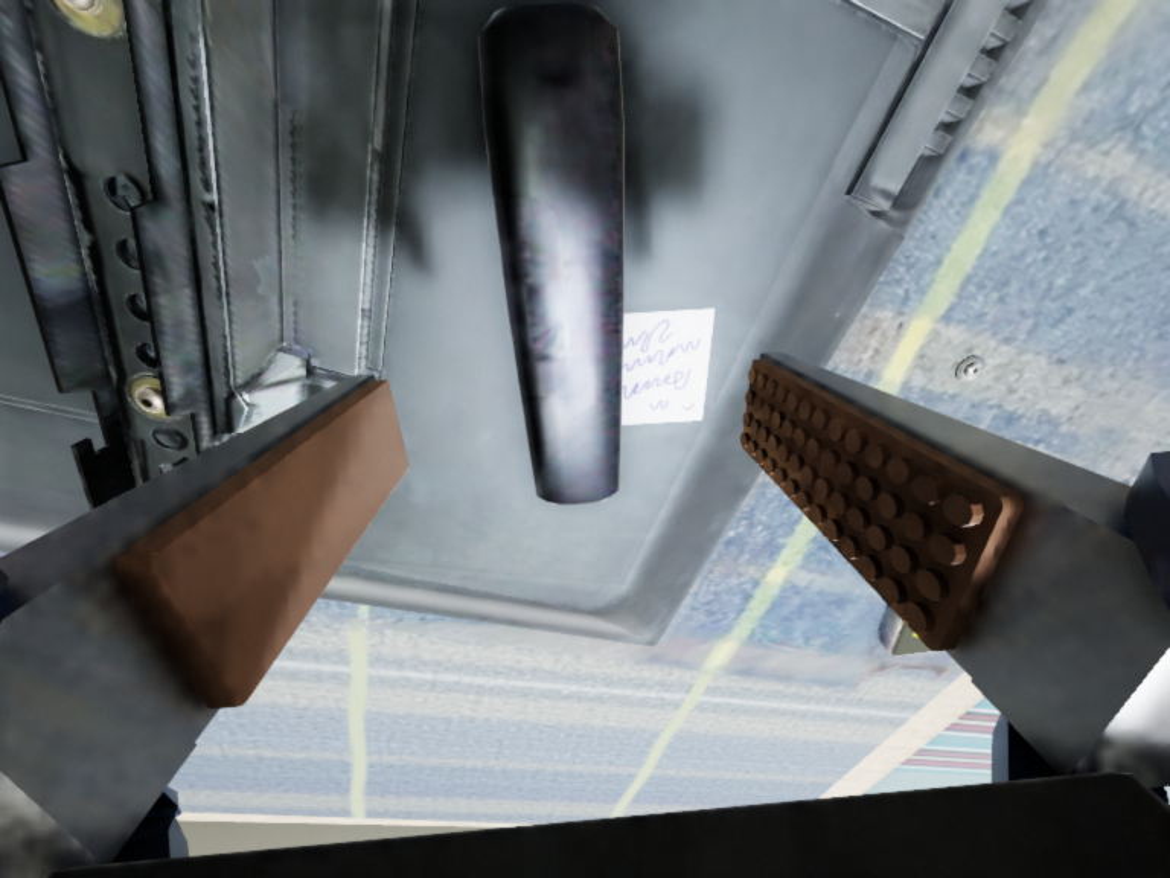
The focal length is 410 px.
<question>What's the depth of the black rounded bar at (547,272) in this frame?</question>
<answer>14.5 centimeters</answer>
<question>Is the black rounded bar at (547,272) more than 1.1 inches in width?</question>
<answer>yes</answer>
